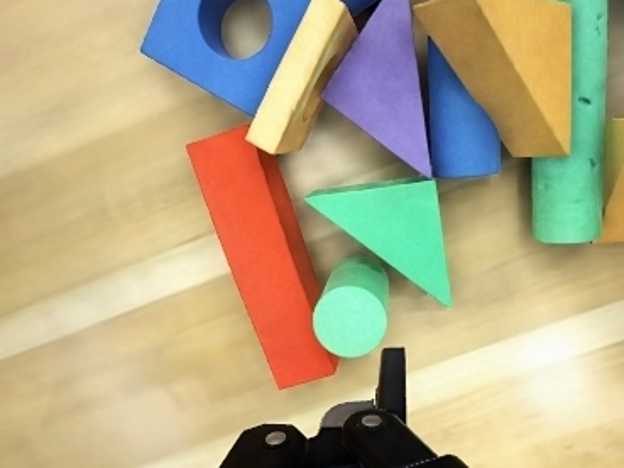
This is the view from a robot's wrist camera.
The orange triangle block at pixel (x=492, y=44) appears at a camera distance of 25.5 cm.
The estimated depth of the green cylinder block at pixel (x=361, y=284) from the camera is 29.2 cm.
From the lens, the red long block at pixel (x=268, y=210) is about 32.2 cm away.
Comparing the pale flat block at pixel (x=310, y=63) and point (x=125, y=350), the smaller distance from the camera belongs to the pale flat block at pixel (x=310, y=63).
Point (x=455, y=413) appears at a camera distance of 36.7 cm.
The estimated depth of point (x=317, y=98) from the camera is 32.6 cm.
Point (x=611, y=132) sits 29.0 cm from the camera.
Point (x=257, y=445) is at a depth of 10.7 cm.
